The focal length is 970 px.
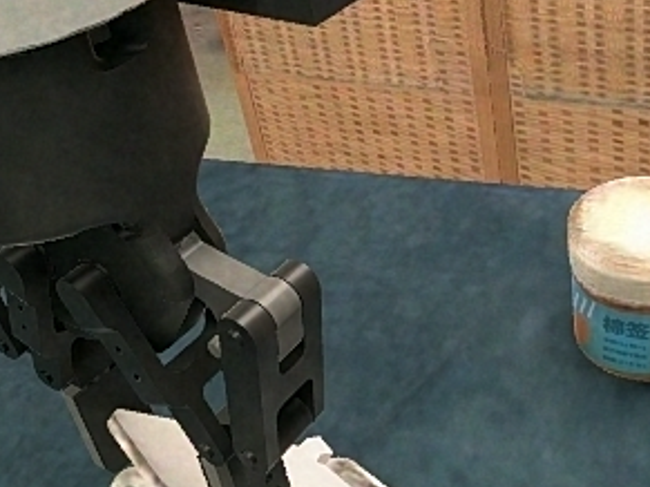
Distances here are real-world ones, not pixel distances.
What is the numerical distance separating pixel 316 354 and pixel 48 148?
0.085 meters

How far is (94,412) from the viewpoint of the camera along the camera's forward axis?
333mm

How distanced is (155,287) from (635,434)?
25.9cm

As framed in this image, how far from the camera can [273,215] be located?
624mm

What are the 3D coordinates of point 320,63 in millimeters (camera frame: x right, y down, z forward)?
(-4, -265, 1448)

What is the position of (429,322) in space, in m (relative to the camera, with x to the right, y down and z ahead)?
(0.056, 0.042, 0.512)

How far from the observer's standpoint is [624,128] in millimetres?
1147

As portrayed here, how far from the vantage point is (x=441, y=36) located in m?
1.257

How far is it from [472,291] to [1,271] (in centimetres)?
29.7

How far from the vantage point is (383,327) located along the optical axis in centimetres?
51.7

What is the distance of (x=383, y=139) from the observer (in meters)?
1.449

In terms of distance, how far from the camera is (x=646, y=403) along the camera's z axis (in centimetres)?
43.6

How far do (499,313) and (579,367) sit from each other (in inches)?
2.32

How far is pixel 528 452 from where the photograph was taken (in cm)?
42.8

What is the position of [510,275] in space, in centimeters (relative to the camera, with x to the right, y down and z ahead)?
(10.2, 1.8, 53.0)

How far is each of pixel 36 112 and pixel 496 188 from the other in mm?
420

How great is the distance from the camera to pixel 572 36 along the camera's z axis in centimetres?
112.2
